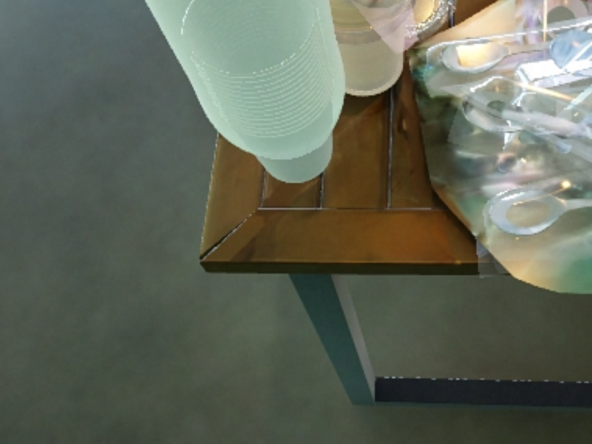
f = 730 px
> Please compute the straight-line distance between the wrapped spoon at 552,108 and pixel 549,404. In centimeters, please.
around 74.3cm
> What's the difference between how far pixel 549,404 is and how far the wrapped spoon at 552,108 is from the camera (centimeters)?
around 60.4cm
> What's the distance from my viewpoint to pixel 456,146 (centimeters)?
around 55.8cm
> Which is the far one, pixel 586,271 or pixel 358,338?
pixel 358,338
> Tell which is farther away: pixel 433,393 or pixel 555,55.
pixel 433,393
